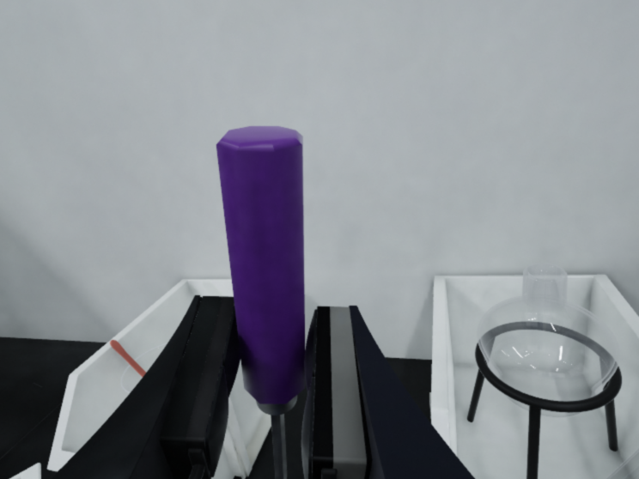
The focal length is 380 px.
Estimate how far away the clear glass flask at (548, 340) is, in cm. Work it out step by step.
Physical size ≈ 6.7 cm
Edges: (499, 379), (588, 310)
Size in the image = √((588 - 499)² + (379 - 310)²) = 113 px
Distance from the camera = focal length · physical size / size in the image = 380 · 6.7 / 113 = 22.5 cm
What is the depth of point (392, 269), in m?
0.410
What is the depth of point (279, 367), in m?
0.102
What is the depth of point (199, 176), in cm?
43.3
